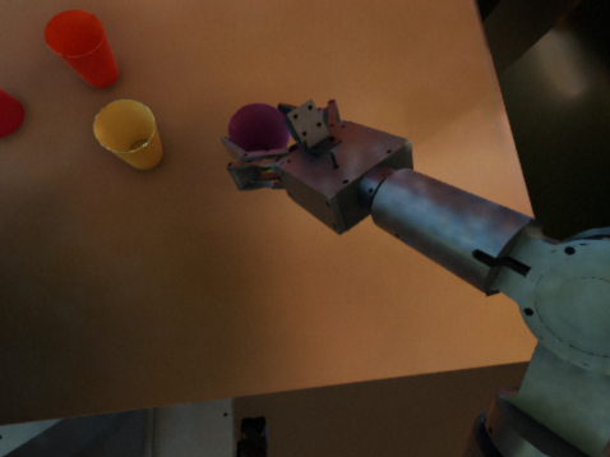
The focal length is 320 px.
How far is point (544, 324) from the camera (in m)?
0.152
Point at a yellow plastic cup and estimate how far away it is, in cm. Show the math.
Location: (132, 130)
Edge pixels: (117, 155), (147, 107)
Size in pixels = √((147 - 117)² + (155 - 107)²) = 57 px
True size ≈ 7.8 cm
Distance from the camera = focal length · true size / size in pixels = 320 · 7.8 / 57 = 43.8 cm
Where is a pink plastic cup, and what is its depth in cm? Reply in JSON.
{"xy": [4, 119], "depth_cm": 46.7}
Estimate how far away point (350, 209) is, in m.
0.243
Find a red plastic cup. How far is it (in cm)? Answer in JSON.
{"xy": [83, 40], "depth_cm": 49.0}
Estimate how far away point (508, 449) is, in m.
0.181
